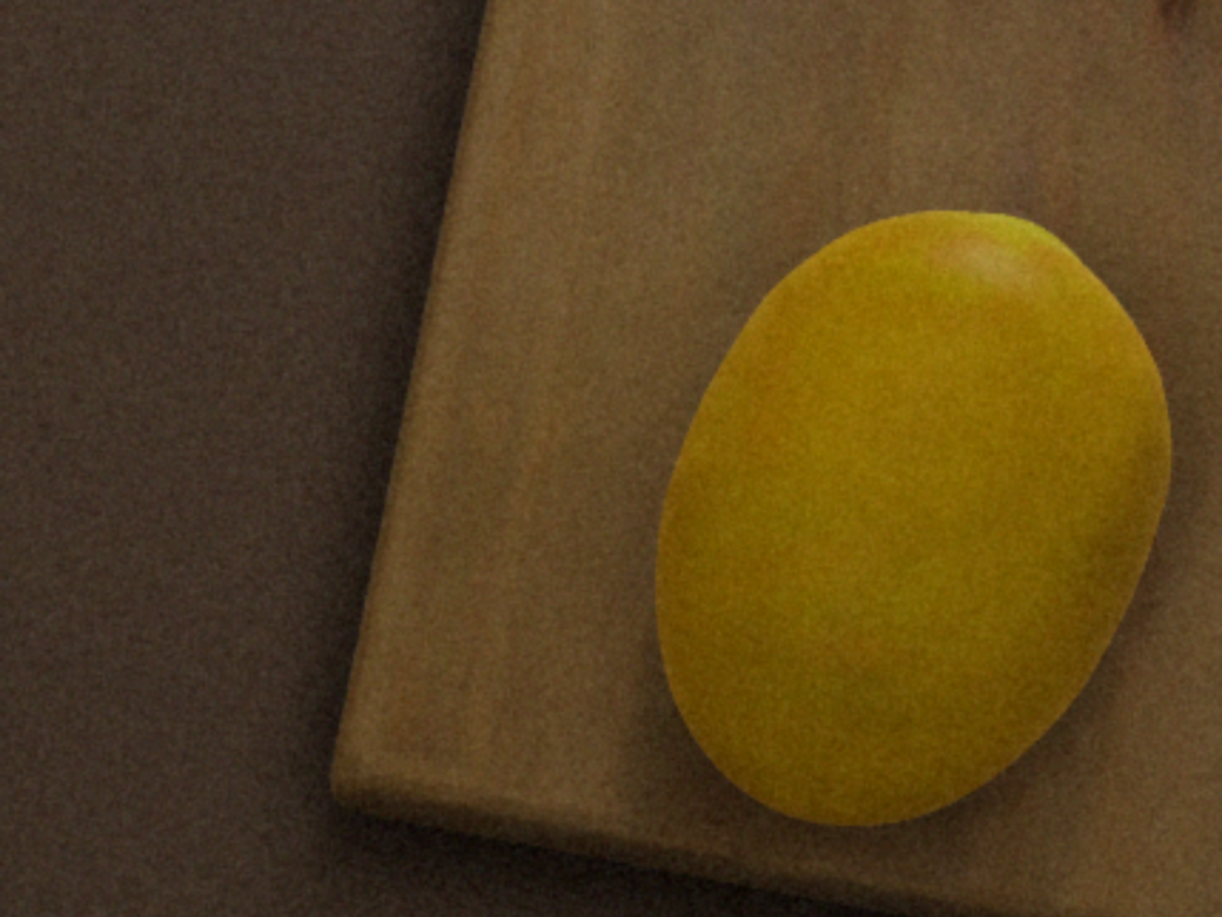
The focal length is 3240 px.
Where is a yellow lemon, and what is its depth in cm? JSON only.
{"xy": [975, 565], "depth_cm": 40.7}
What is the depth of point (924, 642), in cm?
40.4
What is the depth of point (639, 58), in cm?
50.0
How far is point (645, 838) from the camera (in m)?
0.439
